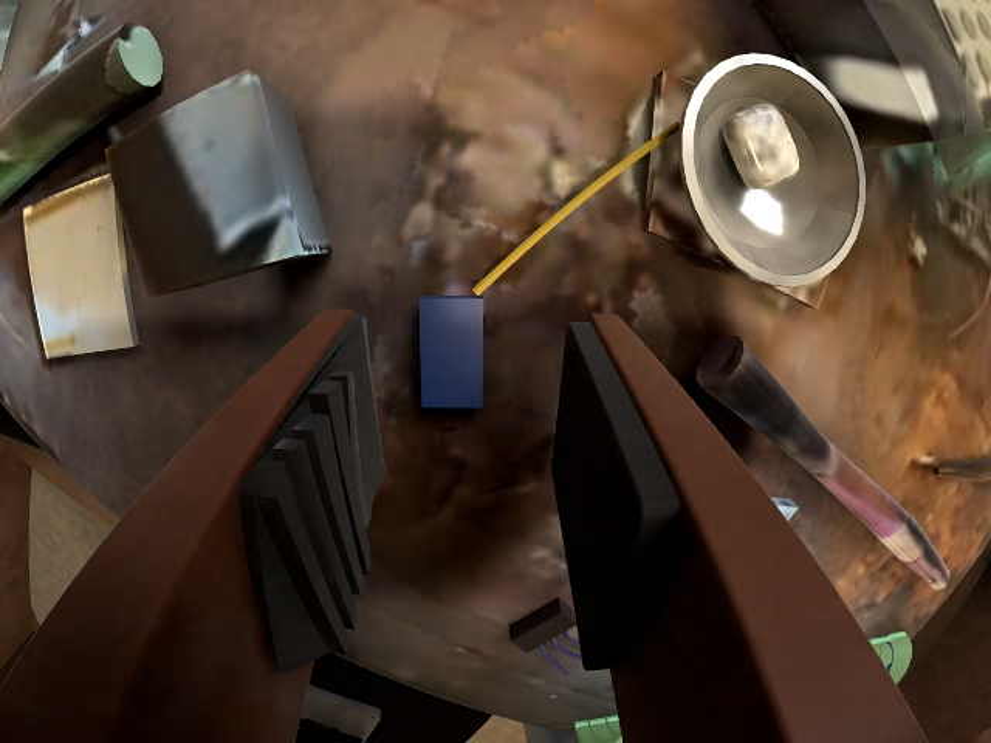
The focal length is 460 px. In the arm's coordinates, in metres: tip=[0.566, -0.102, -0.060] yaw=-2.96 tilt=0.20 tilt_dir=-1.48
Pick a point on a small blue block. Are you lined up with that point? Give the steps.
Small blue block: at (446, 335)
Spot straight below the gripper: (469, 381)
Error right in the picture: about -0.004 m
Error up in the picture: about 0.008 m
Picture right, in the arm's axes = (cos(yaw), sin(yaw)) = (cos(-2.96), sin(-2.96)) = (-0.984, -0.181)
Picture up, in the arm's axes = (-sin(yaw), cos(yaw)) = (0.181, -0.984)
Move = error right * picture right + error up * picture up = -0.004 * (-0.984, -0.181) + 0.008 * (0.181, -0.984) = (0.005, -0.007) m
New position = tip + move = (0.566, -0.102) + (0.005, -0.007) = (0.571, -0.109) m
Distance to move = sqrt(0.005^2 + (-0.007)^2) = 0.009 m
Lined up (within 0.02 m)? 0.009 < 0.02, so yes
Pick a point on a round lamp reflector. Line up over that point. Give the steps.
Round lamp reflector: at (739, 178)
Spot straight below the gripper: (469, 381)
Error right in the picture: about 0.044 m
Error up in the picture: about 0.037 m
Picture right, in the arm's axes = (cos(yaw), sin(yaw)) = (cos(-2.96), sin(-2.96)) = (-0.984, -0.181)
Picture up, in the arm's axes = (-sin(yaw), cos(yaw)) = (0.181, -0.984)
Move = error right * picture right + error up * picture up = 0.044 * (-0.984, -0.181) + 0.037 * (0.181, -0.984) = (-0.037, -0.044) m
New position = tip + move = (0.566, -0.102) + (-0.037, -0.044) = (0.529, -0.146) m
Distance to move = sqrt((-0.037)^2 + (-0.044)^2) = 0.057 m
Lined up to begin with (within 0.02 m)? 0.057 >= 0.02, so no
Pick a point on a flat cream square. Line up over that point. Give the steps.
Flat cream square: at (78, 254)
Spot straight below the gripper: (469, 381)
Error right in the picture: about -0.083 m
Error up in the picture: about 0.025 m
Picture right, in the arm's axes = (cos(yaw), sin(yaw)) = (cos(-2.96), sin(-2.96)) = (-0.984, -0.181)
Picture up, in the arm's axes = (-sin(yaw), cos(yaw)) = (0.181, -0.984)
Move = error right * picture right + error up * picture up = -0.083 * (-0.984, -0.181) + 0.025 * (0.181, -0.984) = (0.086, -0.010) m
New position = tip + move = (0.566, -0.102) + (0.086, -0.010) = (0.652, -0.112) m
Distance to move = sqrt(0.086^2 + (-0.010)^2) = 0.087 m
Lined up to begin with (within 0.02 m)? 0.087 >= 0.02, so no
